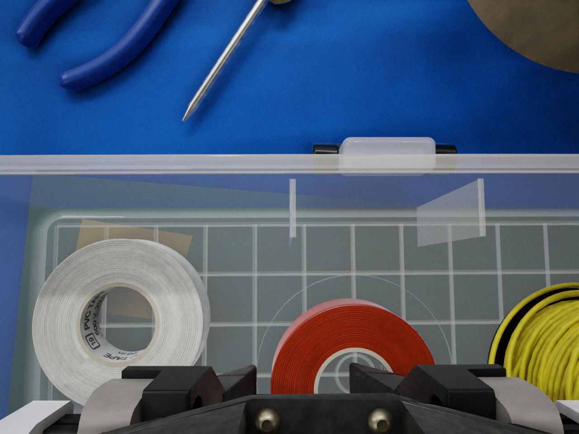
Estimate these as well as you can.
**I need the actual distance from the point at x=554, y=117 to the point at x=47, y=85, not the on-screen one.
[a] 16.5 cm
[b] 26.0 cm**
b

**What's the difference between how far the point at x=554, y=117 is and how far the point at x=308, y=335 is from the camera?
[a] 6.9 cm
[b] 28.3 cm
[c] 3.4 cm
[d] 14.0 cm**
c

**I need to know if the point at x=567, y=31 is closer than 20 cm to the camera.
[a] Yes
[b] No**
a

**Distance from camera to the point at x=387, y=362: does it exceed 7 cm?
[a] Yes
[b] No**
a

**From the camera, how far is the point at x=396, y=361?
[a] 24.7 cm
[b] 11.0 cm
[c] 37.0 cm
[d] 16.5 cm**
d

